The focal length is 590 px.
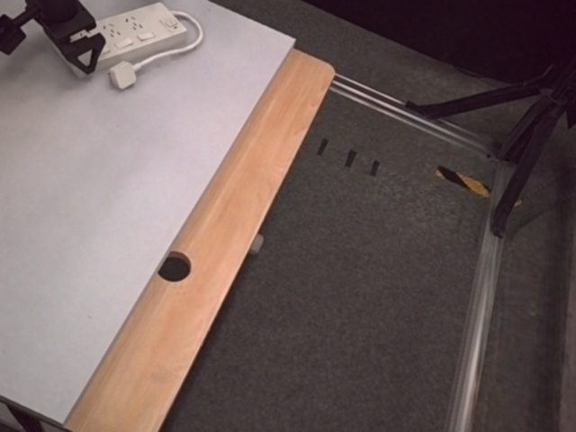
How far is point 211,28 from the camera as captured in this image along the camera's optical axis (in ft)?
3.622

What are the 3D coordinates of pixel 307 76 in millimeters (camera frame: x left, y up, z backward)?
(-37, 266, -1121)

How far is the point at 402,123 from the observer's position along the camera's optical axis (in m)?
1.994

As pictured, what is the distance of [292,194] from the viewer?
1717mm

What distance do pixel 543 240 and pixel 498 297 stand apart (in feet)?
0.984

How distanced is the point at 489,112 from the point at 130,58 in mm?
1508

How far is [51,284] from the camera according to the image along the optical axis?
0.757 meters

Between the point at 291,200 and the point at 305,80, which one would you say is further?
the point at 291,200

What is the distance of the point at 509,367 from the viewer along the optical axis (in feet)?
5.109

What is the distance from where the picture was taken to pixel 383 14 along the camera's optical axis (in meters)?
2.158

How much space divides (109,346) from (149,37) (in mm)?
553

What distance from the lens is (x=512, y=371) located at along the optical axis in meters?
1.553

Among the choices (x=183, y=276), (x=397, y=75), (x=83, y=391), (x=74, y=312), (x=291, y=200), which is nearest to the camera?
(x=83, y=391)

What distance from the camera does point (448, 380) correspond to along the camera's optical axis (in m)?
1.496

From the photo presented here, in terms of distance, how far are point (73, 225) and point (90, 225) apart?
2.2cm

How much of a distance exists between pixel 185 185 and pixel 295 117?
27.0cm

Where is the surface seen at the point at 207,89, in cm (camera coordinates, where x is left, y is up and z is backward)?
(13.9, 21.9, -101.4)

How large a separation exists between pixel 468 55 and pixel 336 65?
509 mm

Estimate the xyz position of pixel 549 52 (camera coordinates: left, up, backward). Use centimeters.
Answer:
(-91.9, 57.4, -205.8)

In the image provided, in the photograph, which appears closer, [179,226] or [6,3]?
[179,226]

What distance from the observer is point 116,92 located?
0.964 meters

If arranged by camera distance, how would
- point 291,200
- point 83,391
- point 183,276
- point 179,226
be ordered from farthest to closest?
point 291,200 → point 183,276 → point 179,226 → point 83,391

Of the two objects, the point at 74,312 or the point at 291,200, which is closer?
the point at 74,312
